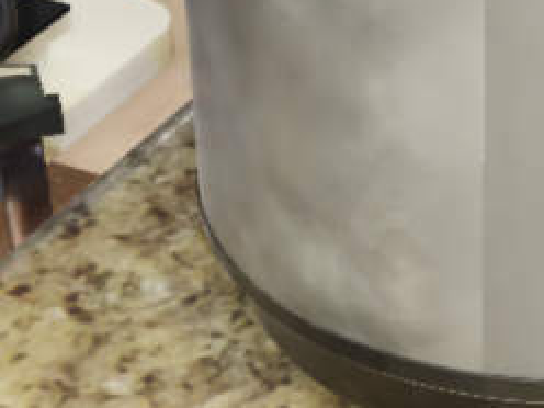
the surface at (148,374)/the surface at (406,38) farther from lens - the surface at (148,374)
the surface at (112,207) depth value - 776 millimeters
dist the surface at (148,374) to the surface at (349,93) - 152 millimeters
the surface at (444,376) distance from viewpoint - 615 millimeters
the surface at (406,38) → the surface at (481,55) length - 20 millimeters
